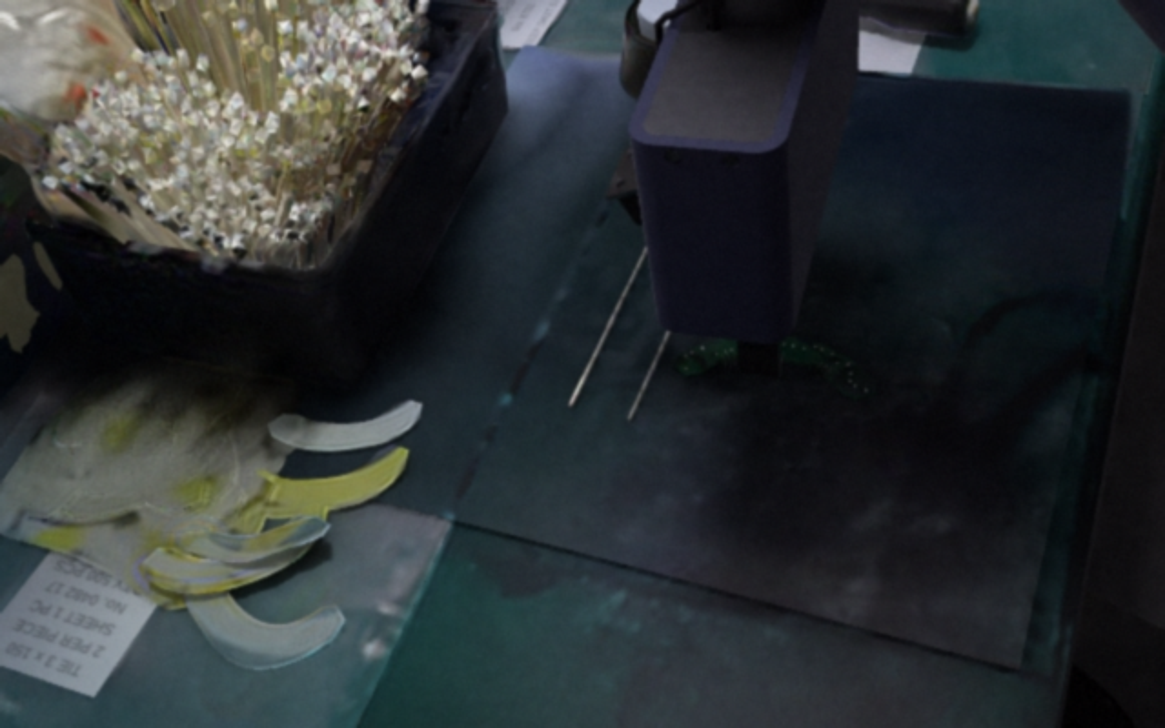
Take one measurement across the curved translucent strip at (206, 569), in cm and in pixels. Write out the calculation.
Real span ≈ 5.6 cm
Edges: (146, 573), (287, 565)
Apparent span = sqrt((287 - 146)^2 + (573 - 565)^2) = 141 px
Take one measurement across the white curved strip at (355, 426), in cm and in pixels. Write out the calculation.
Real span ≈ 6.2 cm
Edges: (274, 437), (420, 418)
Apparent span = sqrt((420 - 274)^2 + (437 - 418)^2) = 147 px
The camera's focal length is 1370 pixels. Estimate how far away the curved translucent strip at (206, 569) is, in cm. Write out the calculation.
Distance from the camera = focal length * real span / apparent span = 1370 * 5.6 / 141 = 54.4 cm
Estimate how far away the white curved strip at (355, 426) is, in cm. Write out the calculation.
Distance from the camera = focal length * real span / apparent span = 1370 * 6.2 / 147 = 57.8 cm
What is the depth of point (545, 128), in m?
0.68
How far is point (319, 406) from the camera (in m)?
0.58
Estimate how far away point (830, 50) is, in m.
0.45
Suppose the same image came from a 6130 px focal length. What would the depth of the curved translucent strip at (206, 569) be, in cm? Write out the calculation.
Distance from the camera = focal length * real span / apparent span = 6130 * 5.6 / 141 = 243.5 cm
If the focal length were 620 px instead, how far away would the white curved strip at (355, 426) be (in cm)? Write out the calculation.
Distance from the camera = focal length * real span / apparent span = 620 * 6.2 / 147 = 26.1 cm
